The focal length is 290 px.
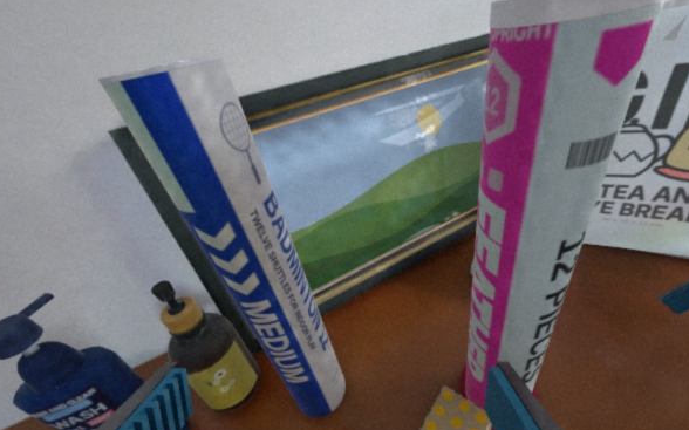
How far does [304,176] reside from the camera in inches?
17.04

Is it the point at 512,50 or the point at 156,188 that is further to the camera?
the point at 156,188

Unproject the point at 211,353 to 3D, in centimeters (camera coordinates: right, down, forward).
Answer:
(-15.3, 16.1, 34.3)

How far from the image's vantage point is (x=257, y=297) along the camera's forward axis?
24.9cm

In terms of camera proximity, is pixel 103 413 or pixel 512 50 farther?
pixel 103 413

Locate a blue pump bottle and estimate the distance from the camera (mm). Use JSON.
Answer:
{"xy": [84, 375], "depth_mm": 287}

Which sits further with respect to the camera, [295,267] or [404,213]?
[404,213]

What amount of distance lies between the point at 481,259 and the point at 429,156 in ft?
1.061

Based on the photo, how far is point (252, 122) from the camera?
14.87 inches

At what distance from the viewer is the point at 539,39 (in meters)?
0.122

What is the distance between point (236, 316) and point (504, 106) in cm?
42.5

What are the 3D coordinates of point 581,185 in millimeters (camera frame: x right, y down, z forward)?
(127, -15, 147)

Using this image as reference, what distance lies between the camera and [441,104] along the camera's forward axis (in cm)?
49.9

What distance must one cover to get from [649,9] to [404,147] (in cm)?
37.5

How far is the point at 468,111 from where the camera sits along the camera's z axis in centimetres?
51.9

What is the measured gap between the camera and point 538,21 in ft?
0.390

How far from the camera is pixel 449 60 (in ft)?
1.498

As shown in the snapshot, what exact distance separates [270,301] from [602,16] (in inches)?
10.55

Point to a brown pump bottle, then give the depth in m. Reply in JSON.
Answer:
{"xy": [192, 329], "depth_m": 0.337}
